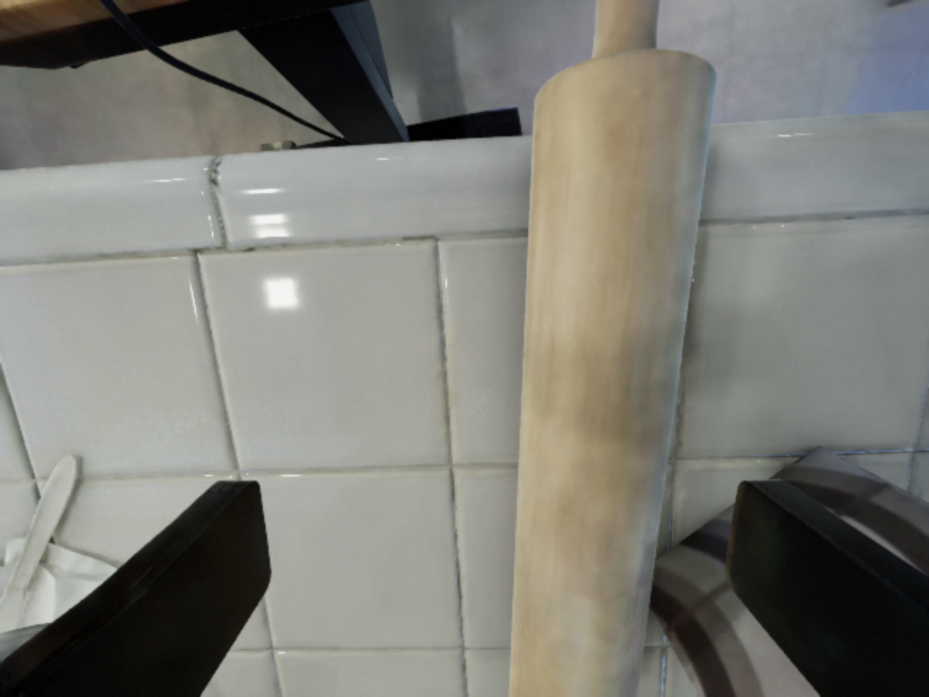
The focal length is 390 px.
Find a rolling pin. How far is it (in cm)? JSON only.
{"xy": [568, 635], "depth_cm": 14.7}
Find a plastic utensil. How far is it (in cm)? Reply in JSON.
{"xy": [55, 508], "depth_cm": 20.6}
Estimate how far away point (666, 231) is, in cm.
11.5
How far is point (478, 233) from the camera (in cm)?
17.2
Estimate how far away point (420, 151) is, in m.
0.17
